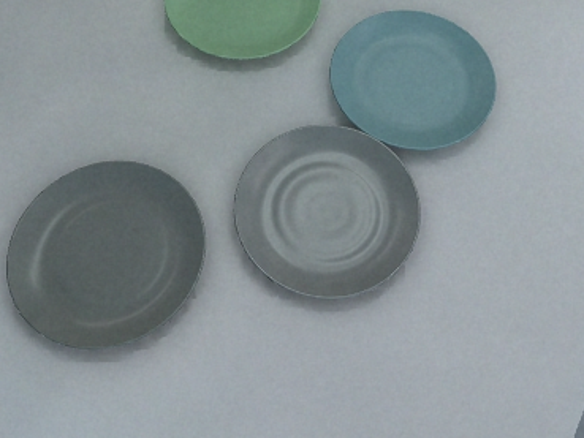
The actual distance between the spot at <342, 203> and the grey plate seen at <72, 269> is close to twenty-seven centimetres.
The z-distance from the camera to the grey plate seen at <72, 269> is fifty-seven centimetres.
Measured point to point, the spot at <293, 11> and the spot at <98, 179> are twenty-nine centimetres apart.
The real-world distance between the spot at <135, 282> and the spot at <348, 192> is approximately twenty-two centimetres.
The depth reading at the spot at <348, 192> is sixty-one centimetres.
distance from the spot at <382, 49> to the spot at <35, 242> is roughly forty-two centimetres
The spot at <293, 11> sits sixty-nine centimetres from the camera.
